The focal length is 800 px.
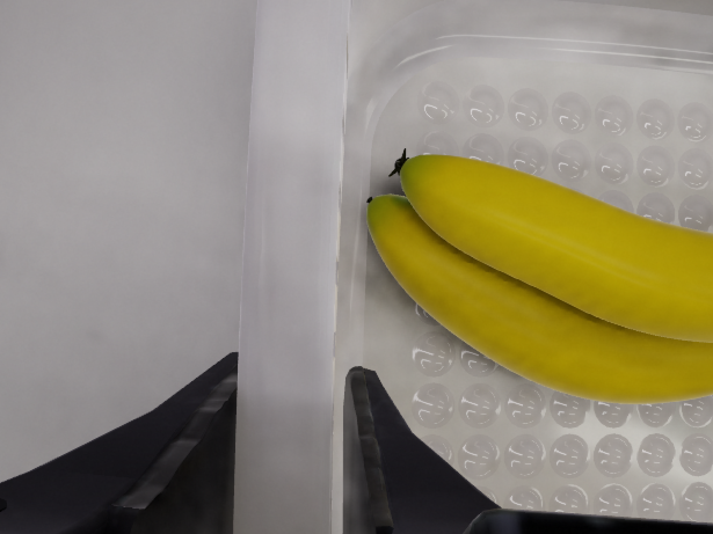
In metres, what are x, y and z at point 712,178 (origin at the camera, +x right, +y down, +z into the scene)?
(0.132, -0.033, 0.295)

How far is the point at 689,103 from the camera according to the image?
0.970 ft

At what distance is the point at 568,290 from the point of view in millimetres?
222

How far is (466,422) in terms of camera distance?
27.2 centimetres

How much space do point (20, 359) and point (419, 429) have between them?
137 mm

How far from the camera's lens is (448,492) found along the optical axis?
0.282 ft

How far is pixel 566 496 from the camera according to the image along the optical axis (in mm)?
277

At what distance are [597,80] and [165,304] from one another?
0.17m

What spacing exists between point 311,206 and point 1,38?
20.8cm

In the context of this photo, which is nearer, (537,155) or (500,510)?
(500,510)

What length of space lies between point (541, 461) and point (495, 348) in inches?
2.23

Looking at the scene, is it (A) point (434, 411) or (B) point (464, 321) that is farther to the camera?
(A) point (434, 411)

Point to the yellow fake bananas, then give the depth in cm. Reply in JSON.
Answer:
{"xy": [526, 268], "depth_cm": 22.2}

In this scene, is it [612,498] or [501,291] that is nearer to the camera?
[501,291]

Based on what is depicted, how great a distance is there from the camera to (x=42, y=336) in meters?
0.27

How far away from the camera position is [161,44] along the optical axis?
11.12 inches

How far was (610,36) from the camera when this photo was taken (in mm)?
287

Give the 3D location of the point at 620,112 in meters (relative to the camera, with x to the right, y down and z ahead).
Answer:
(0.096, -0.056, 0.288)
